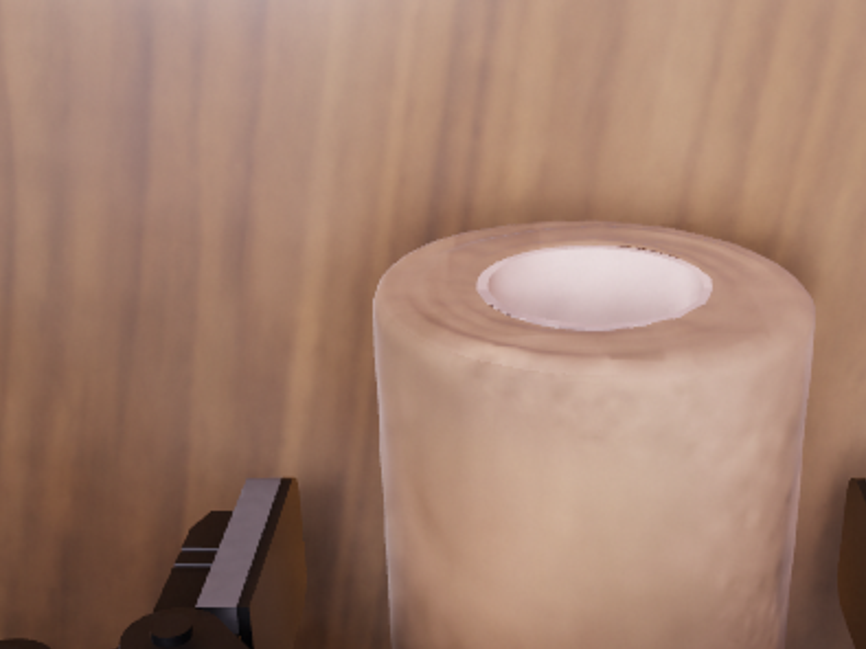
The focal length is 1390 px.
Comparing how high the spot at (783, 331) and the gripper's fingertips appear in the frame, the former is higher.
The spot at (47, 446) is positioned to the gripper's left.
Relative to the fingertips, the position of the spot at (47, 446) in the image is higher.
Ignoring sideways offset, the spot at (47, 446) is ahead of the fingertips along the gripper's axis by 21 mm.
